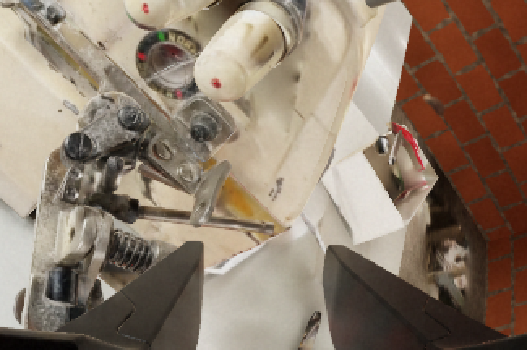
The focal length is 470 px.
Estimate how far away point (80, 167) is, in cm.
12.6
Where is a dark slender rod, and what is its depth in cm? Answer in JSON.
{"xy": [310, 332], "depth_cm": 35.9}
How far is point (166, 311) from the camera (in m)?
0.070
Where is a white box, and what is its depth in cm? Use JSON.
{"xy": [360, 192], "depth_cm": 42.5}
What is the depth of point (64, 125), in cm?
18.0
